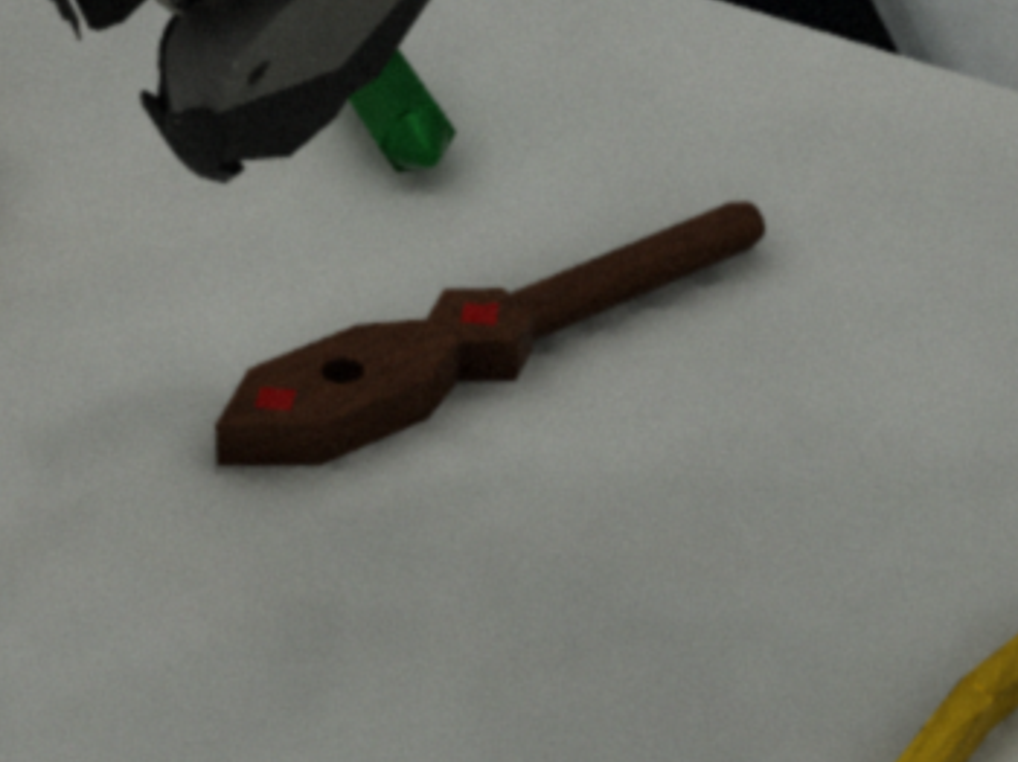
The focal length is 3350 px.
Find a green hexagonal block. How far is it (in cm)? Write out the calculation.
Pixel: (379, 103)
Endpoints: (372, 138), (432, 96)
Size in pixels = √((432 - 372)² + (138 - 96)²) = 73 px
Actual size ≈ 1.6 cm
Distance = focal length · actual size / size in pixels = 3350 · 1.6 / 73 = 73.4 cm
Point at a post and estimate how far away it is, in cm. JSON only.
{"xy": [362, 376], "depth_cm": 65.1}
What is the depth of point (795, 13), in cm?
123.4
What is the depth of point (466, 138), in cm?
75.5
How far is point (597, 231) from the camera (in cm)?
72.2
